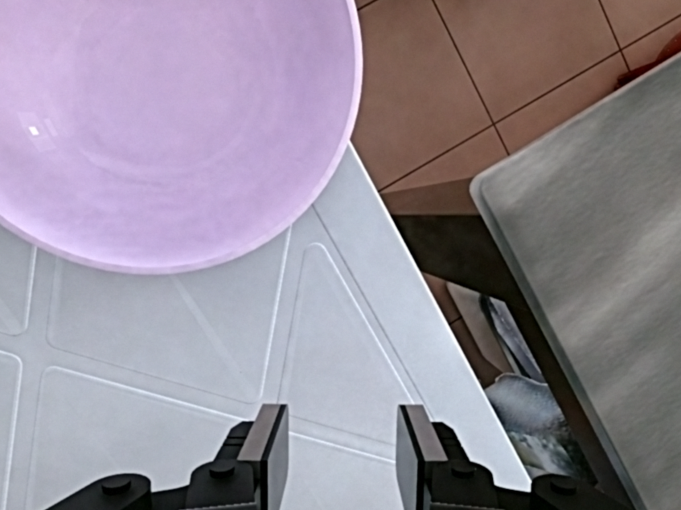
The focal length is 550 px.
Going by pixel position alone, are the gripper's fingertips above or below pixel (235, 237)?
Below
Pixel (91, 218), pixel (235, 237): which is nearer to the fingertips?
Pixel (235, 237)
